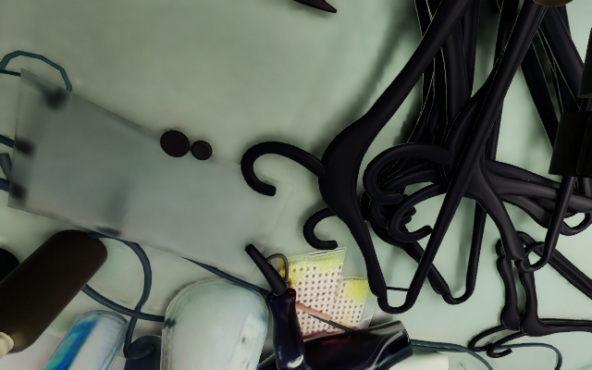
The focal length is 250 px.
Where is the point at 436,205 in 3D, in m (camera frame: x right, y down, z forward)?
(0.154, 0.023, 0.271)

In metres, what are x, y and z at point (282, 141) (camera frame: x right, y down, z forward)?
(-0.012, -0.039, 0.218)

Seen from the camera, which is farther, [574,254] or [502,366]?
[502,366]

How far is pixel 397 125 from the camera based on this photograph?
0.223m

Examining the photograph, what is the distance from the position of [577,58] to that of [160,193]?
34.4cm

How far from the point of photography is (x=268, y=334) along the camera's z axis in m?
0.343

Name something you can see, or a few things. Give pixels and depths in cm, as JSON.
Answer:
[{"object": "black hanger", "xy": [336, 176], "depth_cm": 21.3}, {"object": "small black disc", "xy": [200, 150], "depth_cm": 20.8}]

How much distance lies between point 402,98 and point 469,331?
420 millimetres

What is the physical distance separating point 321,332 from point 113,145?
0.337m

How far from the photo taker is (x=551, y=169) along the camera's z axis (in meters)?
0.095

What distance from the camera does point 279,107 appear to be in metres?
0.205

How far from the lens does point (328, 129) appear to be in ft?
0.715

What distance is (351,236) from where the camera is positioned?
0.278m

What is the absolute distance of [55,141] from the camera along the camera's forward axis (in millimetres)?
191

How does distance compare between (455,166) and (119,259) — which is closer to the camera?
(455,166)

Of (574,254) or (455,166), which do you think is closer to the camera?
(455,166)

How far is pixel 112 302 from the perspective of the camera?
28.2cm

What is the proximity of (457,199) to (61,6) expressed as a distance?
0.326m
